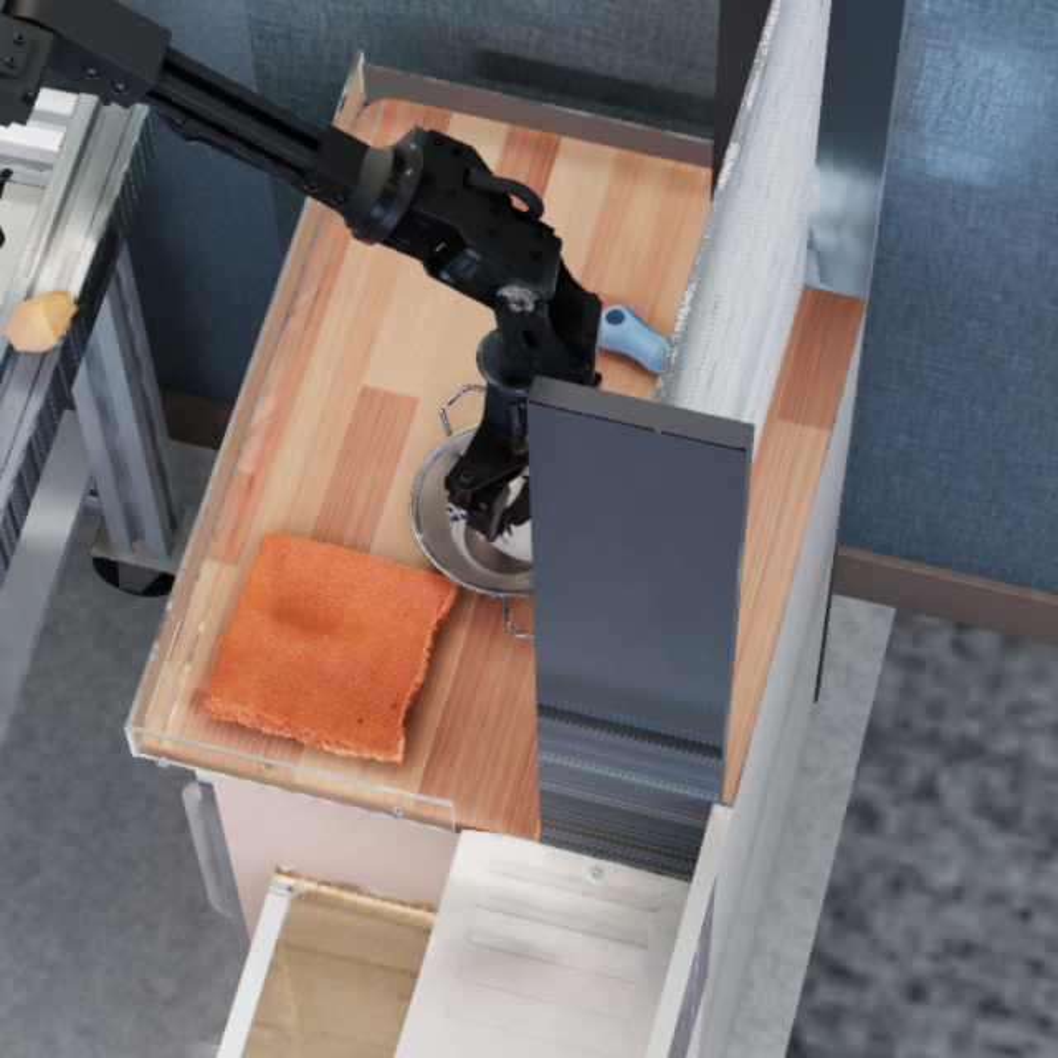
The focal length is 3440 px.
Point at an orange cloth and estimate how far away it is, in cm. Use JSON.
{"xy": [306, 660], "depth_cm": 169.5}
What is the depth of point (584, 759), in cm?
156.2
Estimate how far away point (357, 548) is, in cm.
173.8
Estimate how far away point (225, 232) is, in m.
2.166
